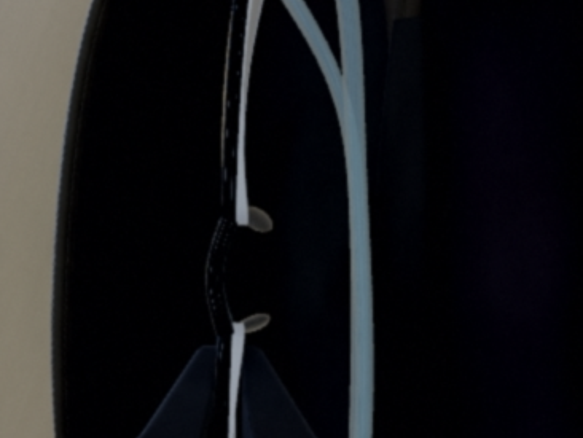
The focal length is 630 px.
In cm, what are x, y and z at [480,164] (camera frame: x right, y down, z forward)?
(4.0, -1.2, 14.1)

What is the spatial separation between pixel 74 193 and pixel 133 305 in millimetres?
35

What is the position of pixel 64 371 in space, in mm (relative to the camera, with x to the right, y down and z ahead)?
(-42, 28, 115)

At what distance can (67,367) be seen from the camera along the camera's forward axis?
116mm

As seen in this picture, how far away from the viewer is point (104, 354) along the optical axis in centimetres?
13.4

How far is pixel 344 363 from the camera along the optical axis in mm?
151

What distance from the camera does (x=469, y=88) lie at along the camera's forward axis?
14.3 cm

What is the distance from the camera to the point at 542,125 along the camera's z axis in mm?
136

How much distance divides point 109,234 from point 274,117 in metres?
0.051

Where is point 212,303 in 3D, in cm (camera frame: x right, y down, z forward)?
(-1.2, 1.3, 9.7)

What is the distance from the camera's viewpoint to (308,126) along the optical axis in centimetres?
15.6

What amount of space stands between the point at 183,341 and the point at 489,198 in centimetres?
7.5

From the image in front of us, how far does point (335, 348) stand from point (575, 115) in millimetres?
72

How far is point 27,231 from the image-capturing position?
7.67 inches

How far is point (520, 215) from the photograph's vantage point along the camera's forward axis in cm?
13.7

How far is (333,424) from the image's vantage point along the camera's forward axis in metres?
0.153
